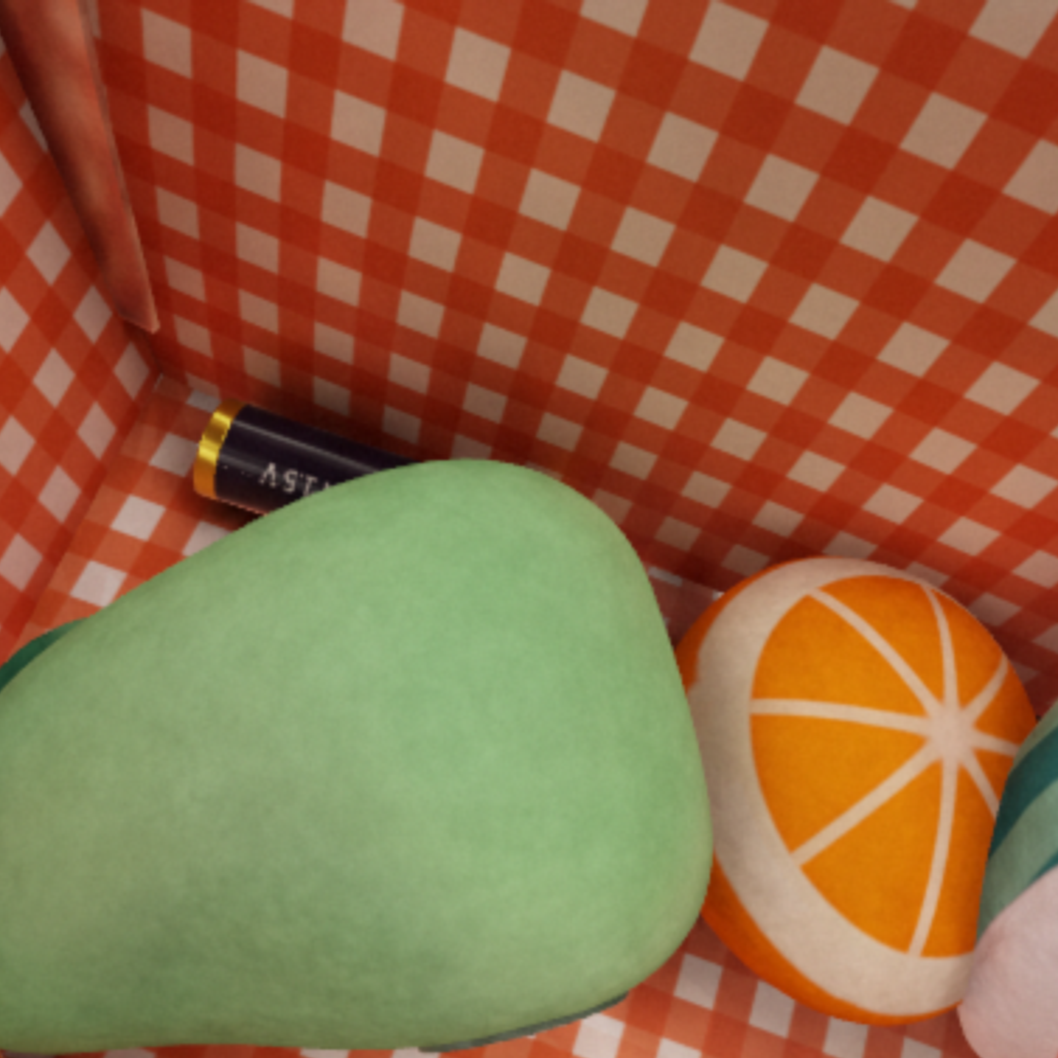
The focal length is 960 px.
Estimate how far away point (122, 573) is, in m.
0.14
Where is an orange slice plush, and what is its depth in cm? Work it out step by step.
Location: (834, 753)
Endpoints: (776, 987), (887, 567)
Size in the image = √((887 - 776)² + (987 - 567)²) = 434 px
Real size ≈ 5.0 cm
Depth = focal length · real size / size in the image = 960 · 5.0 / 434 = 11.1 cm
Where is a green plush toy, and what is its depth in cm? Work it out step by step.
Location: (144, 787)
Endpoints: (187, 558), (310, 1049)
Size in the image = √((310 - 187)² + (1049 - 558)²) = 506 px
Real size ≈ 4.3 cm
Depth = focal length · real size / size in the image = 960 · 4.3 / 506 = 8.2 cm
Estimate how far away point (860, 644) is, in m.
0.11
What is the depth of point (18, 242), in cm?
11.3
